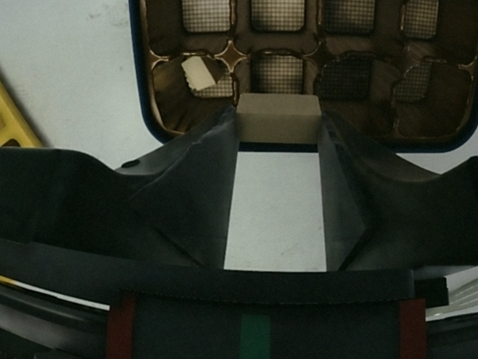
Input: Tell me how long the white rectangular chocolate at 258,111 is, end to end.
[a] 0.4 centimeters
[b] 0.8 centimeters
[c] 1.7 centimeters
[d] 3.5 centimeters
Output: d
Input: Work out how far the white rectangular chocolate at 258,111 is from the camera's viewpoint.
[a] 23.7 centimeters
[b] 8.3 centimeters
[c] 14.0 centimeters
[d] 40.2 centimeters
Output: c
